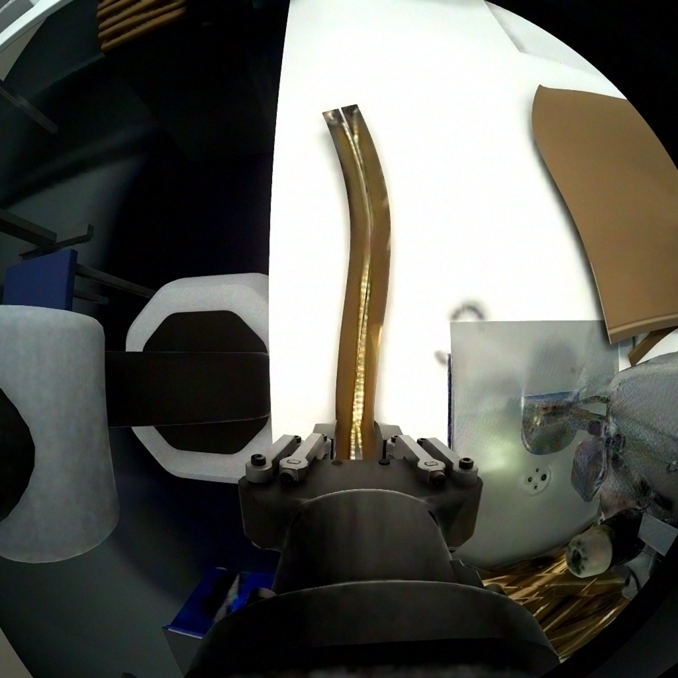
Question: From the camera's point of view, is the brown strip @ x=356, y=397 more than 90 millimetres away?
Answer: yep

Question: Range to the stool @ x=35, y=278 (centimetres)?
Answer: It's about 54.7 centimetres away.

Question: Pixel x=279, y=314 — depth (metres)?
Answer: Its depth is about 0.240 metres.

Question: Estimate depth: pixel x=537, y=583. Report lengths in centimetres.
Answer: About 20.8 centimetres from the camera.

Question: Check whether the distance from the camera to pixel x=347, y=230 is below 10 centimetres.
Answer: nope

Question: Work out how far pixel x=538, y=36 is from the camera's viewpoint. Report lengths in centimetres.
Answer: It's about 24.5 centimetres away.

